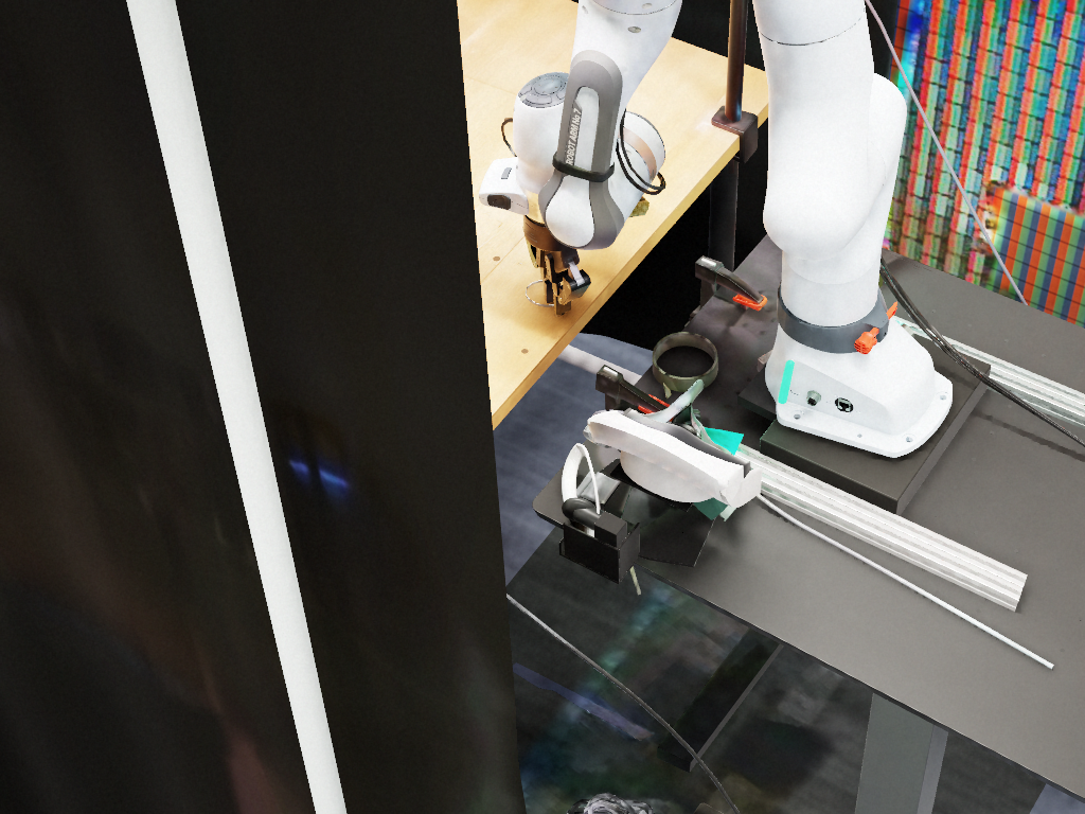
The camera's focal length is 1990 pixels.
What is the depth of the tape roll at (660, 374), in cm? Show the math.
True size ≈ 8.4 cm
Edges: (652, 371), (717, 351)
Apparent size = √((717 - 652)² + (371 - 351)²) = 68 px
Depth = focal length × true size / apparent size = 1990 × 8.4 / 68 = 245.8 cm
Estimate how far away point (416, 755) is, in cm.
203.9
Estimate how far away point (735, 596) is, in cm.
224.7
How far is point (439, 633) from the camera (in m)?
1.861
